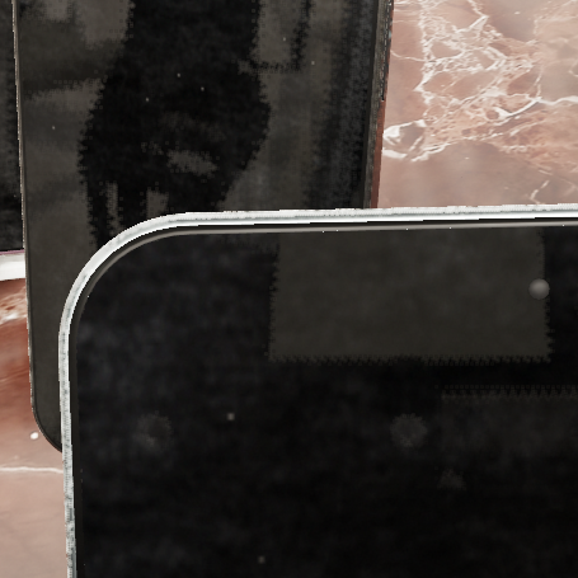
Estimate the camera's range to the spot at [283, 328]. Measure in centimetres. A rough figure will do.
It's roughly 9cm from the lens.
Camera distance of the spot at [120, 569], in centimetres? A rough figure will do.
Estimated at 9cm.
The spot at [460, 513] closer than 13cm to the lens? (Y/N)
Y.
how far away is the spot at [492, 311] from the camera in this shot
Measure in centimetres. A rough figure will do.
Its depth is about 8cm.
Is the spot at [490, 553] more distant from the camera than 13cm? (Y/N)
N.
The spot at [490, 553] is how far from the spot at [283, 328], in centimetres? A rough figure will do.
3cm
